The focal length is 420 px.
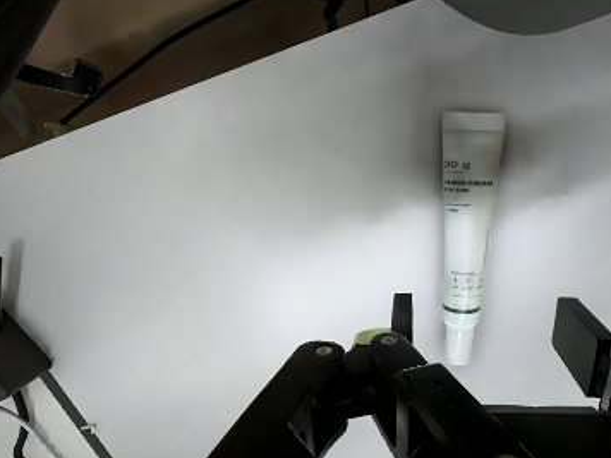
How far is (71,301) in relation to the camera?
306 millimetres

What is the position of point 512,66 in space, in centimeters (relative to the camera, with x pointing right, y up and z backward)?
(10.8, 8.4, -21.2)

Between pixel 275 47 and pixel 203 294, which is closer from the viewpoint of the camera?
pixel 203 294

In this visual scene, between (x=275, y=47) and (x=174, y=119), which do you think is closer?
(x=174, y=119)

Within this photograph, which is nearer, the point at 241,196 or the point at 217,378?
the point at 241,196

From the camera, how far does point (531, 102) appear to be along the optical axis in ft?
0.70

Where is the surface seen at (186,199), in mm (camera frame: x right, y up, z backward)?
(-64, 14, -271)

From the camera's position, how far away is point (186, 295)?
287 millimetres

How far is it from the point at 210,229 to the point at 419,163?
0.423ft

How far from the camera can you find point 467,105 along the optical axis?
221 millimetres

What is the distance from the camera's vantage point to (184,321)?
29.2 cm

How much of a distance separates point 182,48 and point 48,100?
0.32m

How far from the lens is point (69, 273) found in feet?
0.99

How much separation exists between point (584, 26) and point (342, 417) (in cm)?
21.9

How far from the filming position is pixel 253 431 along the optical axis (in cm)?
8.7

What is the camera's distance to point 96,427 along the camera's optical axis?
33.0cm

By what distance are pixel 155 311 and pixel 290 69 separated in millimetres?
170
